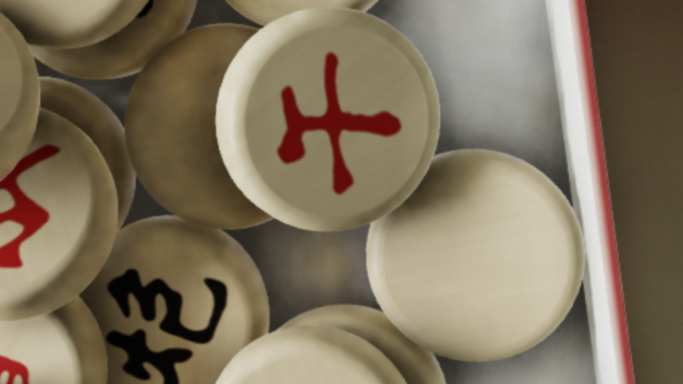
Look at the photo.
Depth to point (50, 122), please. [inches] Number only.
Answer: 8.8
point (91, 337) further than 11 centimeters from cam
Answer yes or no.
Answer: yes
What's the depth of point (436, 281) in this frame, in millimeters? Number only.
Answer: 236
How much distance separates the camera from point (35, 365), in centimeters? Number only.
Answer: 22.8
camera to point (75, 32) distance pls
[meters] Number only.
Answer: 0.219
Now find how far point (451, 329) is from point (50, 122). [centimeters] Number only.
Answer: 9.7
